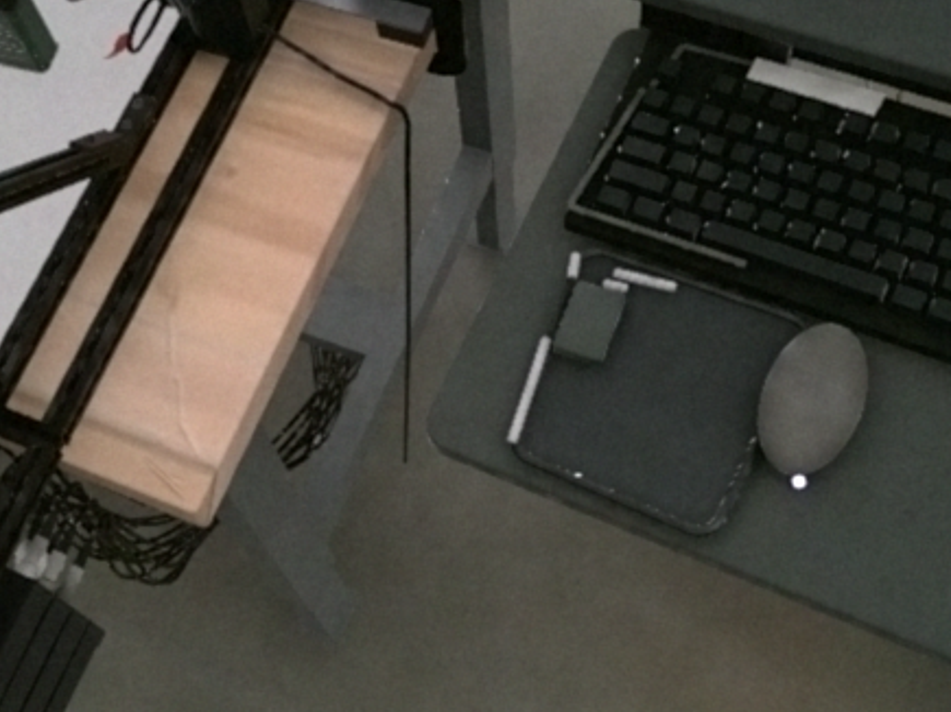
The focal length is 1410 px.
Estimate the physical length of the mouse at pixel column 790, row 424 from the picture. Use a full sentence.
Along its longest axis, the mouse at pixel column 790, row 424 measures 9.6cm.
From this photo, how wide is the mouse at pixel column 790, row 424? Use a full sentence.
The real-world width of the mouse at pixel column 790, row 424 is close to 5.8cm.
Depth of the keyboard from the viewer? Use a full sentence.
The distance from the camera to the keyboard comes out to 90.5cm.
